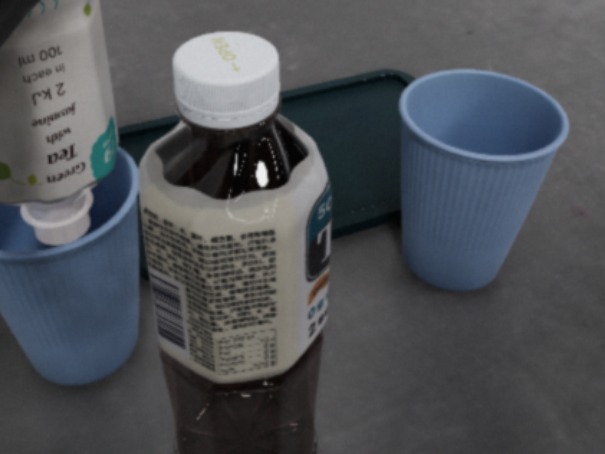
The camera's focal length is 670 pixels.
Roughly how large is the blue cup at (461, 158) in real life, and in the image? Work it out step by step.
True span ≈ 12.1 cm
Opposite edges: (408, 265), (504, 74)
Span in the image = √((504 − 408)² + (265 − 74)²) = 214 px
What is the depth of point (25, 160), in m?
0.246
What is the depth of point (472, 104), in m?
0.383
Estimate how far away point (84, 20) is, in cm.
23.3
